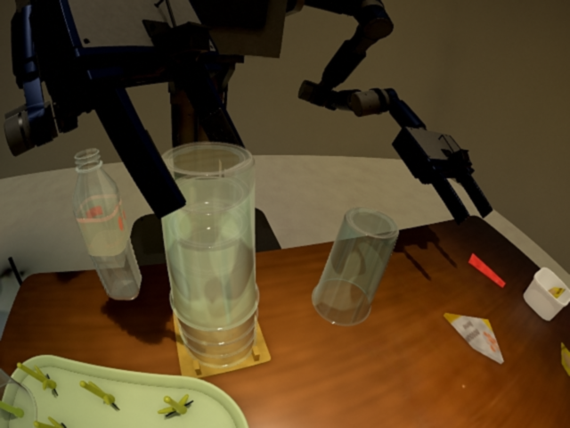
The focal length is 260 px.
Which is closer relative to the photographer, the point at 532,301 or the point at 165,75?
the point at 165,75

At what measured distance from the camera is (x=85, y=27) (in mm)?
88

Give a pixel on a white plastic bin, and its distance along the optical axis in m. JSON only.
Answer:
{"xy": [539, 297], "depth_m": 0.352}

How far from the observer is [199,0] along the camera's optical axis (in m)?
0.311

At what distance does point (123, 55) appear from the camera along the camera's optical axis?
0.116 meters

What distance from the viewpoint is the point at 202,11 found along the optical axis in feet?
1.061

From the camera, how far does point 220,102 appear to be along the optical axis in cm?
20.7

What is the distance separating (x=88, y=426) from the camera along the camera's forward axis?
146 mm

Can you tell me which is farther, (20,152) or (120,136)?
(20,152)

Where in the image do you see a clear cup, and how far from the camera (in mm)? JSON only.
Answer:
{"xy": [373, 242], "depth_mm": 276}

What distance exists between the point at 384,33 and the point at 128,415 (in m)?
0.777

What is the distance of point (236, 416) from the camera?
20.0 centimetres

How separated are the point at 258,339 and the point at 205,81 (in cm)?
29.7

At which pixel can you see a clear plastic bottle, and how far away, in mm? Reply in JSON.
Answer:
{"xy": [108, 218], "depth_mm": 249}

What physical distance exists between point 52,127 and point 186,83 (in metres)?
0.264

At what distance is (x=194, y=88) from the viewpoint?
0.670 ft

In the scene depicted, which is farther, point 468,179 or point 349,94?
point 349,94

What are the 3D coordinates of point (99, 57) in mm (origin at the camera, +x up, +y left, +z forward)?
(86, 102, 100)

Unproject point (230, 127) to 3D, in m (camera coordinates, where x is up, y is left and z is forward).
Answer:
(0.073, 0.047, 0.211)

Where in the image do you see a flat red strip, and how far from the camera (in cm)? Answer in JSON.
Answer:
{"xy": [476, 263], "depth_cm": 48.8}

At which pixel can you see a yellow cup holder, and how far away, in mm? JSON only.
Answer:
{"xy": [186, 363], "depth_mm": 260}
